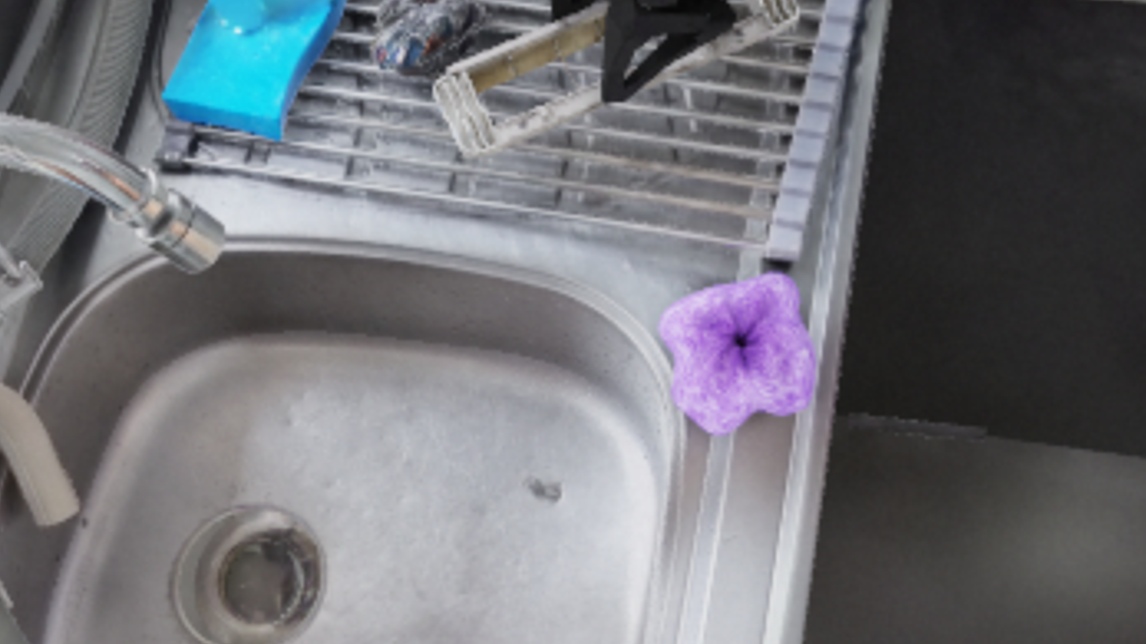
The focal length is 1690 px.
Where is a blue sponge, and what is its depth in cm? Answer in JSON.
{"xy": [259, 18], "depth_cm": 98.1}
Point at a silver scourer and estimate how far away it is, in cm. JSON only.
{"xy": [407, 44], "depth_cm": 91.5}
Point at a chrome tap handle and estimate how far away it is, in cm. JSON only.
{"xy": [18, 292], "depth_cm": 84.3}
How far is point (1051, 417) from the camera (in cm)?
158.6
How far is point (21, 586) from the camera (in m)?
0.955
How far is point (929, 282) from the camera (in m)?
1.416
